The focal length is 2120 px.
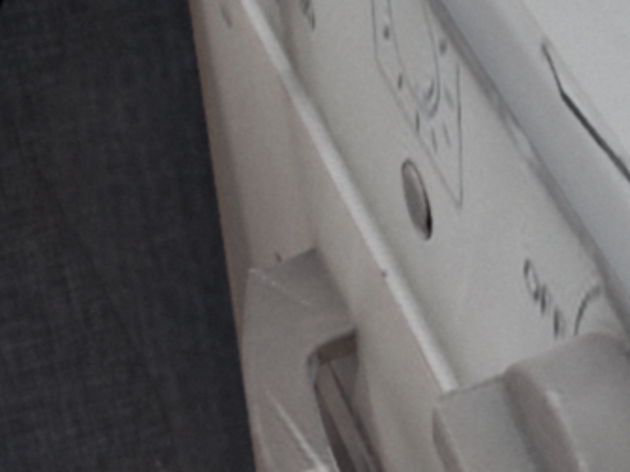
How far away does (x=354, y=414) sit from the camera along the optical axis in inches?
17.66

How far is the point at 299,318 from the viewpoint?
0.43m

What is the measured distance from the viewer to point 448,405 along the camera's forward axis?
0.28m

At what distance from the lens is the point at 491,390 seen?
0.916ft

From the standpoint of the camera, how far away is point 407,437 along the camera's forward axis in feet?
1.32

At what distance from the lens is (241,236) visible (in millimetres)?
539
